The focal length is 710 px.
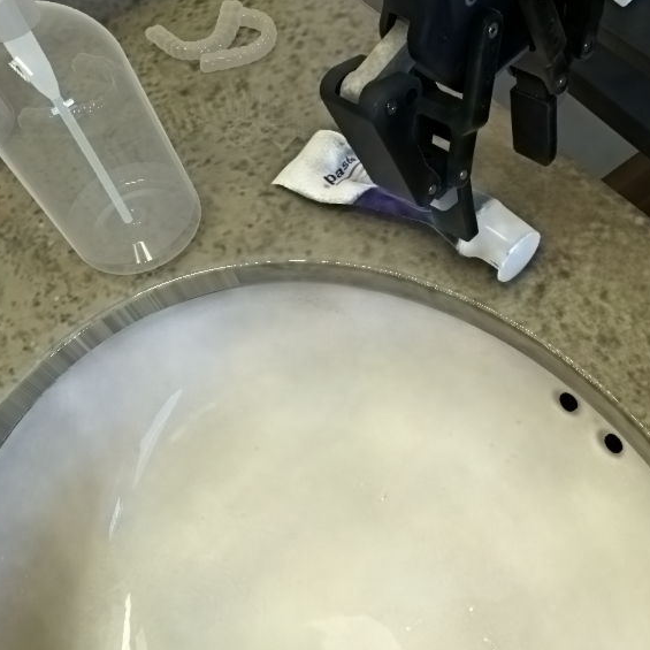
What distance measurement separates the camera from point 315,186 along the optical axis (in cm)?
42.2

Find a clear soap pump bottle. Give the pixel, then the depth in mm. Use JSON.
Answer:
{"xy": [115, 201], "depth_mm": 373}

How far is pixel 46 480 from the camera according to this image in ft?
1.424

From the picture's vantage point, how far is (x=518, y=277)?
0.374m

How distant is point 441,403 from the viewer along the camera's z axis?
435mm

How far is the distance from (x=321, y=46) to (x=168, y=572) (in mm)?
363

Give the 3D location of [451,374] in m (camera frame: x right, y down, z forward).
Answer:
(0.077, 0.030, 0.425)

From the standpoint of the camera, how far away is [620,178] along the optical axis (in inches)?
53.75

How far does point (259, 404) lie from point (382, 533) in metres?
0.115

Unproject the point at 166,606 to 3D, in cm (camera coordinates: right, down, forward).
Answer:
(-9.9, 17.9, 46.3)

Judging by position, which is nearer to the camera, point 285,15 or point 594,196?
point 594,196

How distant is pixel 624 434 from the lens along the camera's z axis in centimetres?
33.5

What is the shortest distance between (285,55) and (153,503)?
0.310 m

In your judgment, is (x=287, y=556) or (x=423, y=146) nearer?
(x=423, y=146)

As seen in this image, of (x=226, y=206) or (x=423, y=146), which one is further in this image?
(x=226, y=206)

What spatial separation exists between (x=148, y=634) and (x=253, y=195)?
0.280 m

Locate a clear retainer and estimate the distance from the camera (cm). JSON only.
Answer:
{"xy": [163, 38], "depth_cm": 51.7}

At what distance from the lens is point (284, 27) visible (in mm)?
517

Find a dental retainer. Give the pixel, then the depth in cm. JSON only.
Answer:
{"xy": [239, 58], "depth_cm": 49.7}

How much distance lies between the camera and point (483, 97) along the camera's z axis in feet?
0.856
